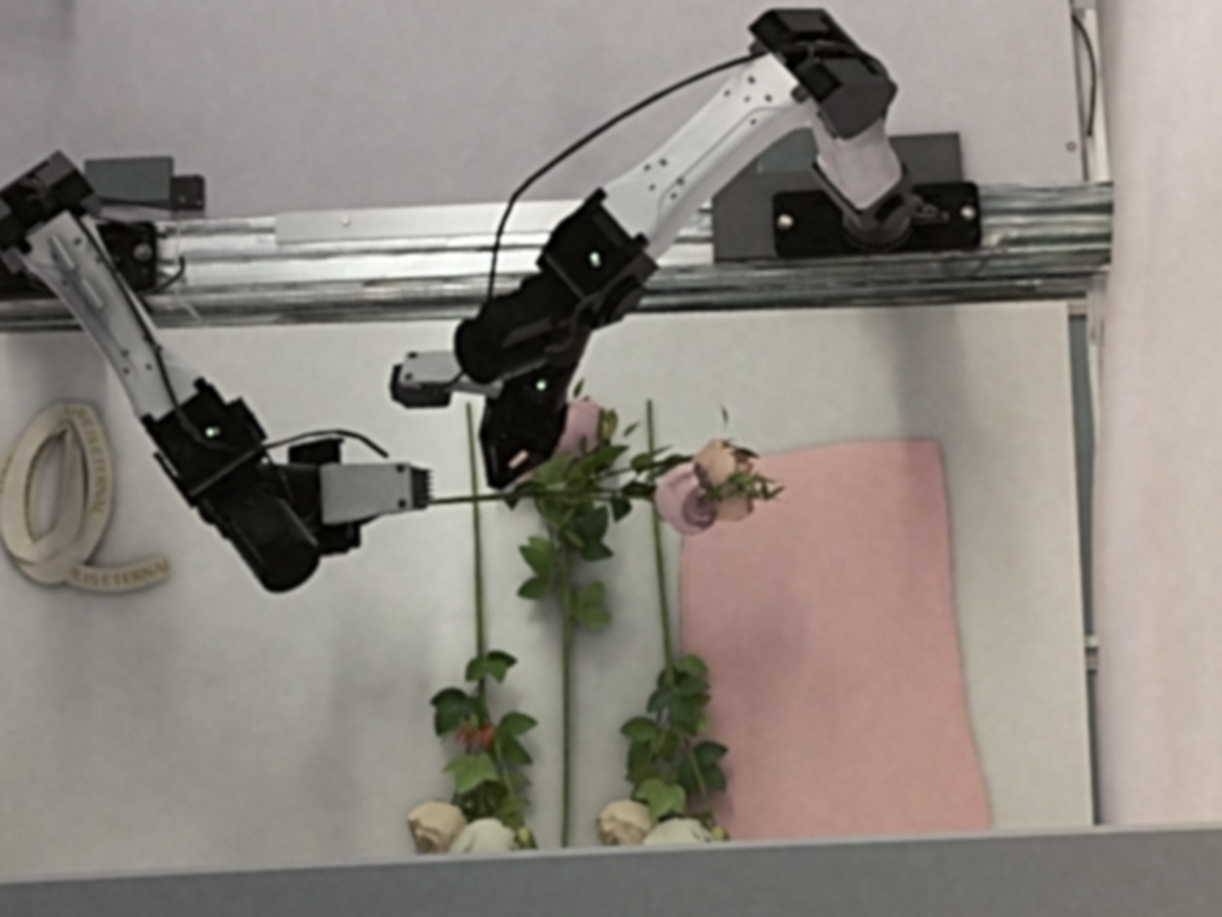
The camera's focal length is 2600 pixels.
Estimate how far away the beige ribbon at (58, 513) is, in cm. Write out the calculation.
Actual span: about 11.6 cm
Edges: (2, 538), (114, 489)
Span in the image = sqrt((114 - 2)^2 + (538 - 489)^2) = 122 px
Distance = focal length * actual span / span in the image = 2600 * 11.6 / 122 = 247.2 cm
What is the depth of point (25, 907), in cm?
151.7
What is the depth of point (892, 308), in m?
2.508
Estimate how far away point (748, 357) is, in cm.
250.2
